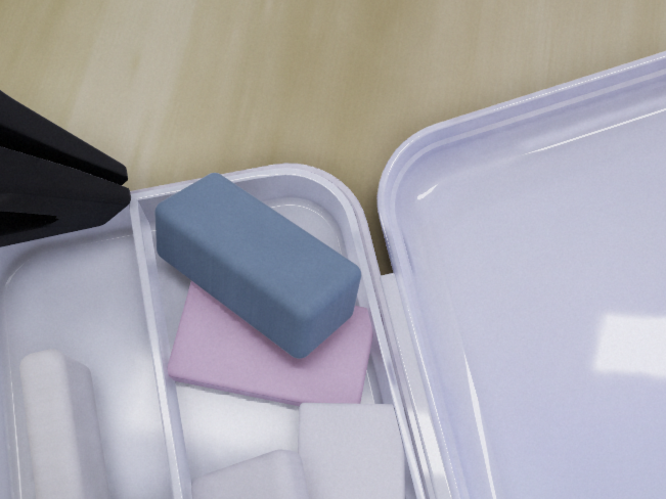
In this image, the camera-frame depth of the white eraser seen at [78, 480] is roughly six inches.
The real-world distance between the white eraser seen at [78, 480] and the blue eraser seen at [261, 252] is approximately two inches.
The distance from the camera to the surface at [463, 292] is seven inches.
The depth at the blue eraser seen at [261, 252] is six inches.
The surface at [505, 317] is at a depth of seven inches.
